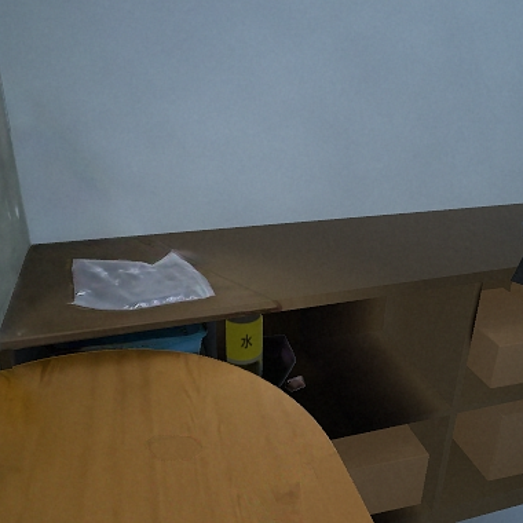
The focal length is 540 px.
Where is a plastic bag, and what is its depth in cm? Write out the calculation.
Position in the image: (169, 278)
Opposite edges: (74, 286), (204, 277)
Size in pixels = √((204 - 74)² + (286 - 277)²) = 130 px
Physical size ≈ 21.5 cm
Distance from the camera = focal length × physical size / size in pixels = 540 × 21.5 / 130 = 89.3 cm
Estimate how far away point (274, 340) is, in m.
1.117
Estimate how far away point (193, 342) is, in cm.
89.4
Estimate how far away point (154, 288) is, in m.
0.874
